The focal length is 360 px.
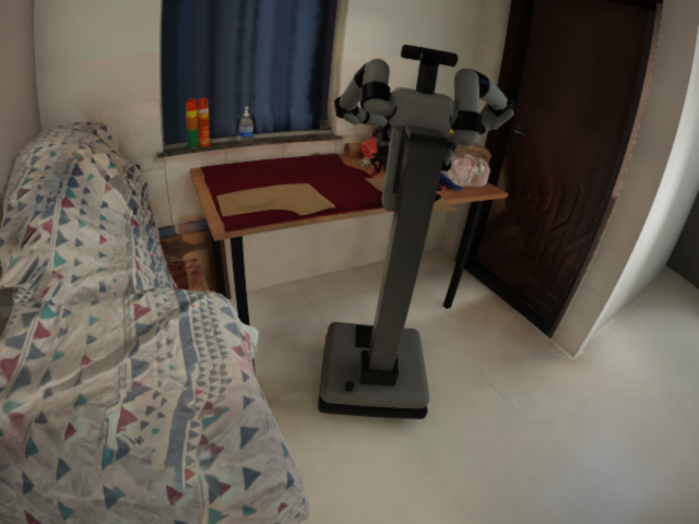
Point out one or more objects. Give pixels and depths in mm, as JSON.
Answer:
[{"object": "multicoloured spray can", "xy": [192, 134], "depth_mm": 1547}, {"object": "red fabric", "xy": [345, 187], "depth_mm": 1563}]

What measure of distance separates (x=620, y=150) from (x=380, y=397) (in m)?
1.817

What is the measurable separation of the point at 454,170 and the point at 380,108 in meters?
0.822

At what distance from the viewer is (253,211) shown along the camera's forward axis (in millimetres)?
1271

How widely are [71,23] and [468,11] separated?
2.252 m

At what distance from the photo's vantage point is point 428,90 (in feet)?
3.257

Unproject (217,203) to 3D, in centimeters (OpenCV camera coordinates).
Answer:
(-50.8, -22.5, 131.1)

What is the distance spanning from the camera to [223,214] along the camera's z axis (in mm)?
1233

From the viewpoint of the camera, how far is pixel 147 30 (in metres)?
1.179

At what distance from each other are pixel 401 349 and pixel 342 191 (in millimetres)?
782

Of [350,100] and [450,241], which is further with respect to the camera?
[450,241]

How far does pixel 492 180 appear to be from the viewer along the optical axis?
7.734 feet

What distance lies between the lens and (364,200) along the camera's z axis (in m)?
1.457

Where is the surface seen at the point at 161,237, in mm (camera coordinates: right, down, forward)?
(-1002, -131, 1730)

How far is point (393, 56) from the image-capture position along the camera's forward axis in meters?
1.837

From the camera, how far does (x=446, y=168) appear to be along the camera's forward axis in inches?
49.83

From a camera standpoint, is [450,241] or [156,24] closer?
[156,24]

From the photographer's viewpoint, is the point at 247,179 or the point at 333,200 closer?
the point at 333,200
